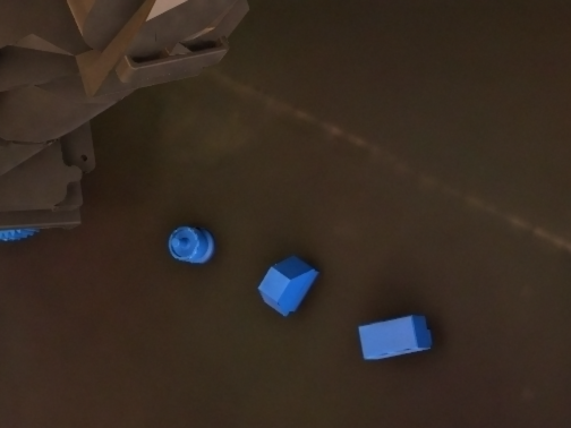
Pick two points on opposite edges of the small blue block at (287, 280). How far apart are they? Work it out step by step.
True size ≈ 2.1 cm
Endpoints: (271, 307), (301, 259)
Size in pixels = √((301 − 271)² + (307 − 259)²) = 57 px
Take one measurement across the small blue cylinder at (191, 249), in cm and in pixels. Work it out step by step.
True size ≈ 1.4 cm
Endpoints: (191, 262), (193, 227)
Size in pixels = √((193 − 191)² + (262 − 227)²) = 35 px
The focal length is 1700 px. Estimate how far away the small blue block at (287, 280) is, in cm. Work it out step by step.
Distance from the camera = focal length × true size / size in pixels = 1700 × 2.1 / 57 = 62.6 cm
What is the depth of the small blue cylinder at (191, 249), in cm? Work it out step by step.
Distance from the camera = focal length × true size / size in pixels = 1700 × 1.4 / 35 = 68.0 cm
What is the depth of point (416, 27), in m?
0.64
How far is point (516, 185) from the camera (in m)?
0.62
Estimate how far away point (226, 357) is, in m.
0.67
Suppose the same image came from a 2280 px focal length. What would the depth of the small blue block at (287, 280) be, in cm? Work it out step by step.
Distance from the camera = focal length × true size / size in pixels = 2280 × 2.1 / 57 = 84.0 cm
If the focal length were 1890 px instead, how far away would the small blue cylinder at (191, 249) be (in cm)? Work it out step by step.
Distance from the camera = focal length × true size / size in pixels = 1890 × 1.4 / 35 = 75.6 cm
